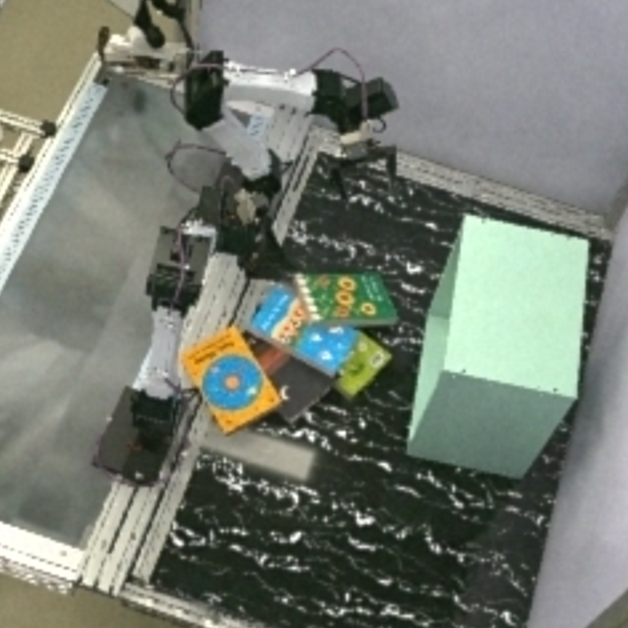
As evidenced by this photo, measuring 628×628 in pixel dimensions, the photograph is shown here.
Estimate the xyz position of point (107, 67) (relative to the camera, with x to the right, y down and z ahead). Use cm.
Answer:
(-49.5, -58.6, 286.0)

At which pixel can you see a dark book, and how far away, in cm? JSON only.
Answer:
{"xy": [280, 365], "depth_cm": 239.7}

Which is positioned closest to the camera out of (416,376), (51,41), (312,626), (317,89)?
(312,626)

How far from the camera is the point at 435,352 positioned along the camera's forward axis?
247.5cm

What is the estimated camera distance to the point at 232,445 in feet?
7.621

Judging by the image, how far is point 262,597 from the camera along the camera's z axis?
2163 mm

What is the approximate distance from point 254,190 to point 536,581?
0.996 meters

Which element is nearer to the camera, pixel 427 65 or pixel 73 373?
pixel 73 373

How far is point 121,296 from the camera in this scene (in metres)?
2.476

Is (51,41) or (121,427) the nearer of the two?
(121,427)

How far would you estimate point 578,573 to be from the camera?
6.420 feet

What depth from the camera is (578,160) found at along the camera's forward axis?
8.748 feet

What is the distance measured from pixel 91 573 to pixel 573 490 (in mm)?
927

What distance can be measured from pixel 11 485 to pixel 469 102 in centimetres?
127.8

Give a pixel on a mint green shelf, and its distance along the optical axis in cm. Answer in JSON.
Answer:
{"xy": [488, 403], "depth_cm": 212.9}

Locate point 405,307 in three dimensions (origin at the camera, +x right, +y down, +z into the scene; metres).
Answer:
(0.198, -0.013, 2.546)

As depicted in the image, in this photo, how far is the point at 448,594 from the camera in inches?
86.99

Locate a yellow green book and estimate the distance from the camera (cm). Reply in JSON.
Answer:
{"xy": [373, 360], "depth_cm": 244.0}

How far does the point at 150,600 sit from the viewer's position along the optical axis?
85.62 inches

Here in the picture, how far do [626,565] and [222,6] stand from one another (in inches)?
60.61
